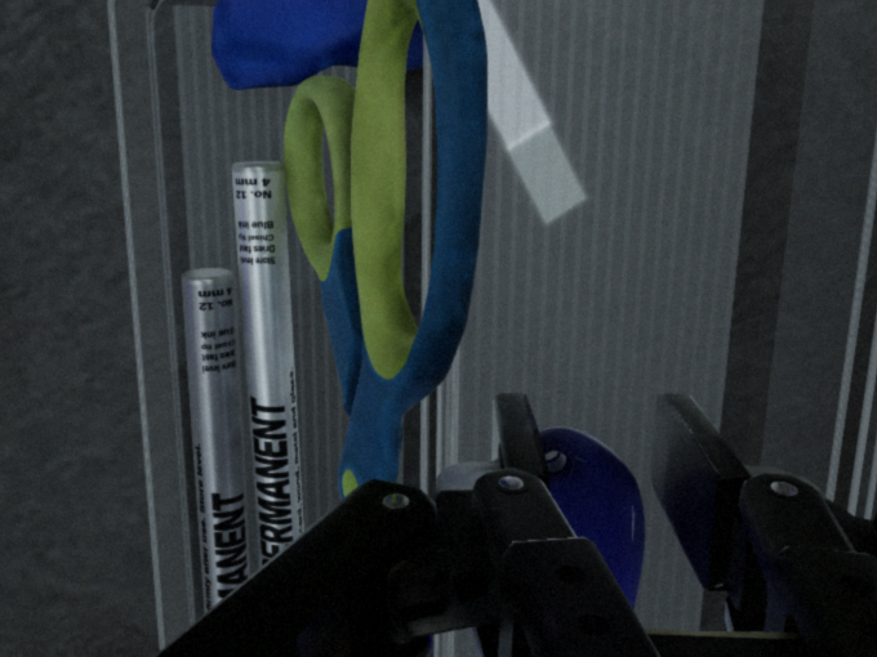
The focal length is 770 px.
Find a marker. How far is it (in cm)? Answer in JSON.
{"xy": [205, 325], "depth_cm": 19.2}
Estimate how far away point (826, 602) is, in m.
0.09
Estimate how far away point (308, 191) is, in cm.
19.2
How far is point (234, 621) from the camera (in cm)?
9.0
